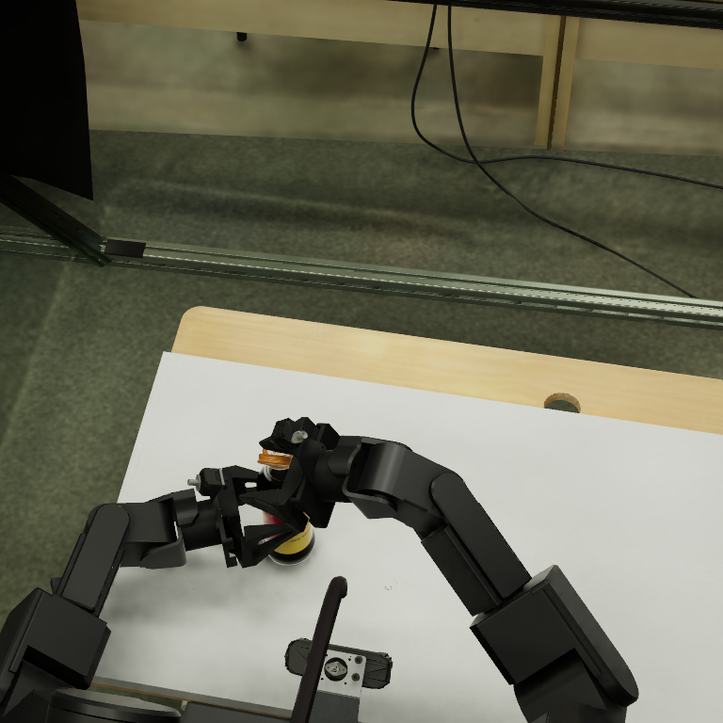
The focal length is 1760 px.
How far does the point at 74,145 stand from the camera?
10.687ft

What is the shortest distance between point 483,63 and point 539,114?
279 millimetres

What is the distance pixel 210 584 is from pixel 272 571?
7.9 centimetres

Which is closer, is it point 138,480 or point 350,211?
point 138,480

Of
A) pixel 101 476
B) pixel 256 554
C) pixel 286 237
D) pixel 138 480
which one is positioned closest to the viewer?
pixel 256 554

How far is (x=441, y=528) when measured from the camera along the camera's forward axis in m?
1.901

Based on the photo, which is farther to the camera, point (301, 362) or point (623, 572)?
point (301, 362)

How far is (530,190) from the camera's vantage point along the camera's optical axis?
3485mm

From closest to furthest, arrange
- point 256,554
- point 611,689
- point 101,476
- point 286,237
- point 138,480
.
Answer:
1. point 611,689
2. point 256,554
3. point 138,480
4. point 101,476
5. point 286,237

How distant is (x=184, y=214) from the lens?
3454 mm

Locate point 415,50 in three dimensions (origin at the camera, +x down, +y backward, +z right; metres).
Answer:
(-0.658, -3.722, 0.114)

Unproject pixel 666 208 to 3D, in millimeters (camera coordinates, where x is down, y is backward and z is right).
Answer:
(-300, -3455, 599)

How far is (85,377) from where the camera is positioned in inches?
126.79

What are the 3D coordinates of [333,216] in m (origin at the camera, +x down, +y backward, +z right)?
(-0.285, -3.449, -0.054)

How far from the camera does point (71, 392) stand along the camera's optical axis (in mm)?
3202

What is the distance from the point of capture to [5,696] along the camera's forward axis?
1907mm

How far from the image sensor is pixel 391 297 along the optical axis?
10.918 ft

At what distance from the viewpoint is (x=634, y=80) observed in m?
3.664

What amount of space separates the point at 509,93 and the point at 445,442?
4.863 feet

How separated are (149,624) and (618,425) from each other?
2.207 feet

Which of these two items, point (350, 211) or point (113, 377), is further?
point (350, 211)

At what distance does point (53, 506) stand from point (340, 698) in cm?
159.5

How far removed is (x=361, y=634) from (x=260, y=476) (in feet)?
0.785
